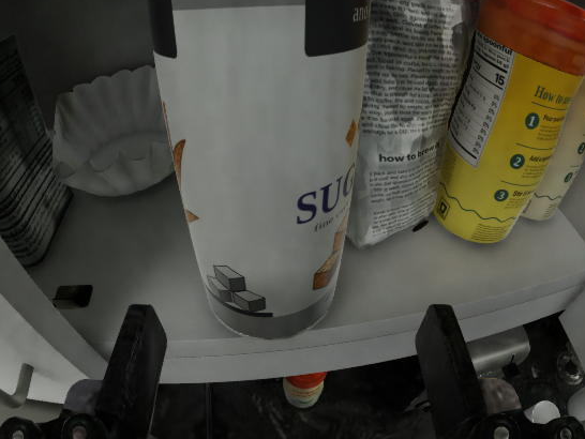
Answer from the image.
| nearer of the white canister at (276,150) and the creamer bottle at (304,397) | The white canister |
| nearer of the yellow container at (506,85) and pixel (428,425) | The yellow container at (506,85) |
| nearer of pixel (522,304) and pixel (20,318) | Pixel (20,318) |
| nearer of pixel (515,287) and pixel (266,279) | Pixel (266,279) |
